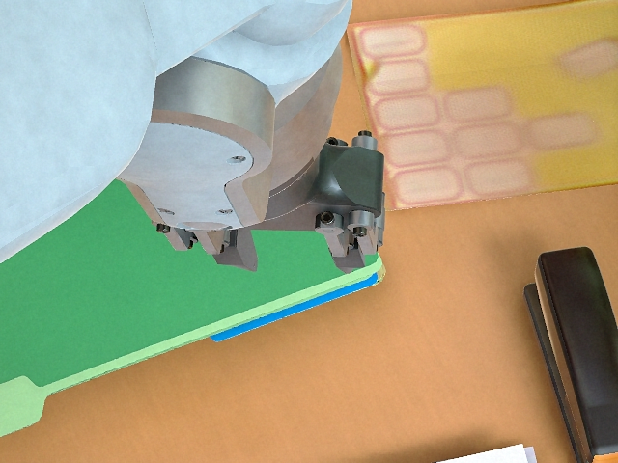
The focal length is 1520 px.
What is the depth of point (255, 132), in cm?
38.5
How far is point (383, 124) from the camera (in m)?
0.94
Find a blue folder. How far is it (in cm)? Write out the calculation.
Pixel: (293, 311)
Edges: (213, 340), (377, 277)
Apparent size = √((377 - 213)² + (340 - 277)²) = 176 px
Actual size ≈ 9.7 cm
Depth = focal length · actual size / apparent size = 1520 · 9.7 / 176 = 83.8 cm
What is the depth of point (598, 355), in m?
0.79
